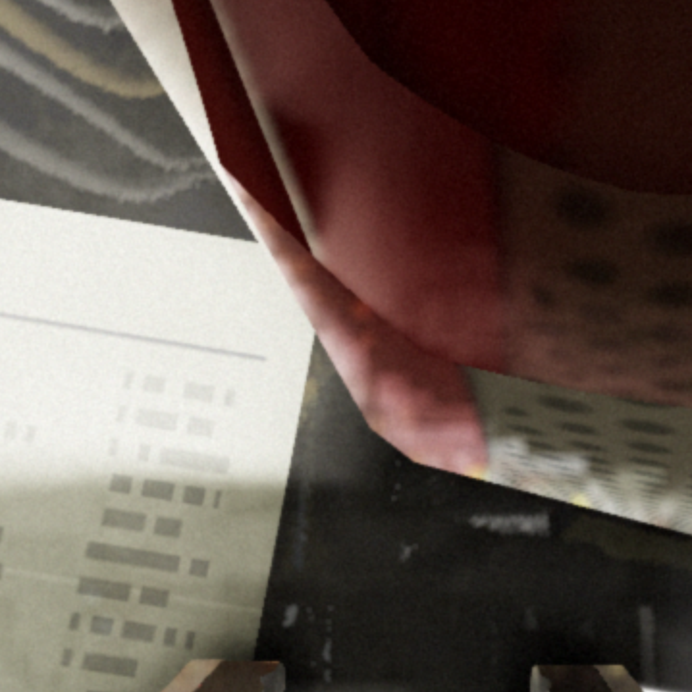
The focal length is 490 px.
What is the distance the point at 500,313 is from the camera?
1.05 inches

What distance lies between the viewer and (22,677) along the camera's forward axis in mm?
86

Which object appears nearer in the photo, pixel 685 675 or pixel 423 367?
pixel 423 367

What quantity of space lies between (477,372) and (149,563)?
0.089m

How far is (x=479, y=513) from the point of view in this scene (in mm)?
82

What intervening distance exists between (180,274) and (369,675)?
0.266 feet

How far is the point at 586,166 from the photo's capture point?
0.038 metres

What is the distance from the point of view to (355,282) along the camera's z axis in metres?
0.034

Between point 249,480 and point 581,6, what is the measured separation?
0.081 metres

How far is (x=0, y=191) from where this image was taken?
0.372 ft

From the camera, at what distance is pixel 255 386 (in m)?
0.095

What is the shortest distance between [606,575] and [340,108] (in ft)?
0.288

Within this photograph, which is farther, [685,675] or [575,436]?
[685,675]

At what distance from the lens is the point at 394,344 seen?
0.065 feet

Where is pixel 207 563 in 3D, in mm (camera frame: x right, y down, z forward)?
(-24, 40, 87)

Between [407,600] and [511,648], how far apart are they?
0.020m

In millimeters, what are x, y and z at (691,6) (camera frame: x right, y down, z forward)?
(18, -17, 26)

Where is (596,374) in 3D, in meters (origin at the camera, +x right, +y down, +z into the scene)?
(0.016, 0.002, 0.029)

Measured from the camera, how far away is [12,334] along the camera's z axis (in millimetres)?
105

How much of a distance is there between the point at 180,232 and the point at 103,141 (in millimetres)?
24
